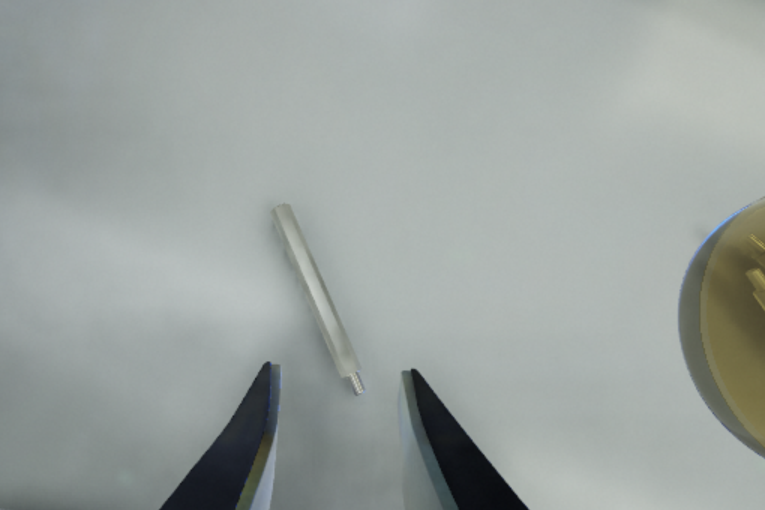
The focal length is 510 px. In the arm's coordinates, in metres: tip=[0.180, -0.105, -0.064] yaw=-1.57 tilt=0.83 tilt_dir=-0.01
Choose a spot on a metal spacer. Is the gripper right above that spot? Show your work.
Metal spacer: at (321, 308)
Spot straight below the gripper: (325, 372)
Error right in the picture: about -0.001 m
Error up in the picture: about 0.016 m
Picture right, in the arm's axes = (cos(yaw), sin(yaw)) = (cos(-1.57), sin(-1.57)) = (0.001, -1.000)
Picture up, in the arm's axes = (-sin(yaw), cos(yaw)) = (1.000, 0.001)
Move = error right * picture right + error up * picture up = -0.001 * (0.001, -1.000) + 0.016 * (1.000, 0.001) = (0.016, 0.001) m
Target = tip + move = (0.180, -0.105) + (0.016, 0.001) = (0.196, -0.104) m
Length of the move = sqrt(0.016^2 + 0.001^2) = 0.016 m
Lined up (within 0.02 m)? 0.016 < 0.02, so yes
